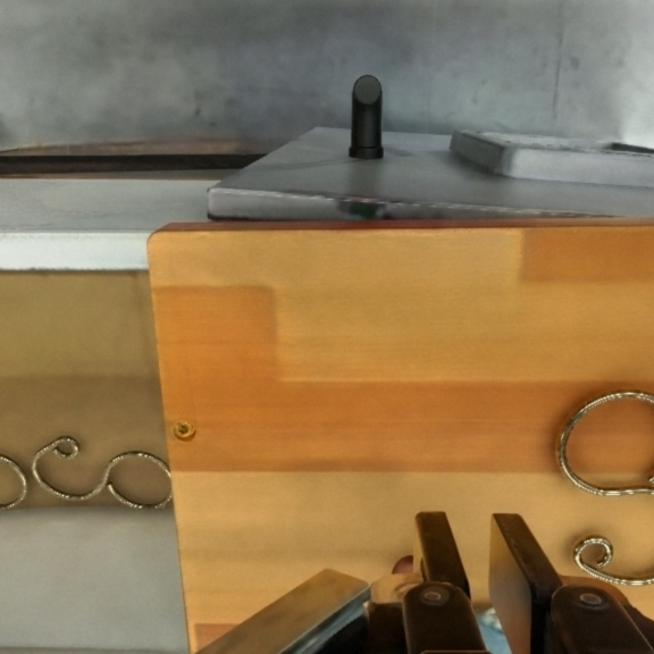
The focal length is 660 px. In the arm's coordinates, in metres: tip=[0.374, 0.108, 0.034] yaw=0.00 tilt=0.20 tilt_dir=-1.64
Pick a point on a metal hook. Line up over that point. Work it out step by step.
Metal hook: at (23, 475)
Spot straight below the gripper: (445, 450)
Offset right in the picture ≈ -0.195 m
Offset up in the picture ≈ -0.074 m
Picture right, in the arm's axes = (cos(yaw), sin(yaw)) = (cos(0.00), sin(0.00)) = (1.000, 0.000)
Picture up, in the arm's axes = (-sin(yaw), cos(yaw)) = (0.000, 1.000)
Move = offset right * picture right + offset up * picture up = -0.195 * (1.000, 0.000) + (-0.074) * (0.000, 1.000) = (-0.195, -0.074) m
New position = tip + move = (0.374, 0.108) + (-0.195, -0.074) = (0.179, 0.034) m
Distance to move = sqrt((-0.195)^2 + (-0.074)^2) = 0.209 m
Lined up before moving (within 0.02 m)? 0.209 >= 0.02, so no
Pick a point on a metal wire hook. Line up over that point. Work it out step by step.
Metal wire hook: at (35, 471)
Spot straight below the gripper: (445, 450)
Offset right in the picture ≈ -0.189 m
Offset up in the picture ≈ -0.073 m
Picture right, in the arm's axes = (cos(yaw), sin(yaw)) = (cos(0.00), sin(0.00)) = (1.000, 0.000)
Picture up, in the arm's axes = (-sin(yaw), cos(yaw)) = (0.000, 1.000)
Move = offset right * picture right + offset up * picture up = -0.189 * (1.000, 0.000) + (-0.073) * (0.000, 1.000) = (-0.189, -0.073) m
New position = tip + move = (0.374, 0.108) + (-0.189, -0.073) = (0.185, 0.035) m
Distance to move = sqrt((-0.189)^2 + (-0.073)^2) = 0.203 m
Lined up before moving (within 0.02 m)? 0.203 >= 0.02, so no
